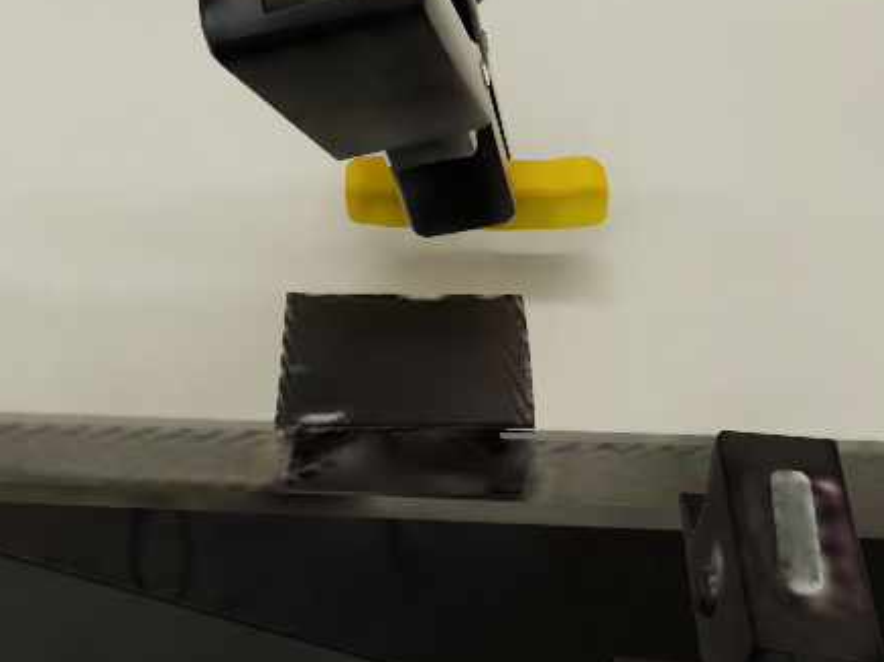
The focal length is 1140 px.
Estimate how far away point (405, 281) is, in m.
0.245
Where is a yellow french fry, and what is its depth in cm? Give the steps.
Pixel: (551, 193)
Endpoints: (542, 160), (545, 229)
Apparent size = sqrt((545 - 542)**2 + (229 - 160)**2) = 69 px
True size ~ 1.4 cm
Depth = focal length * true size / apparent size = 1140 * 1.4 / 69 = 23.1 cm
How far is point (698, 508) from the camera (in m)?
0.172
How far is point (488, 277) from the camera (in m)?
0.244
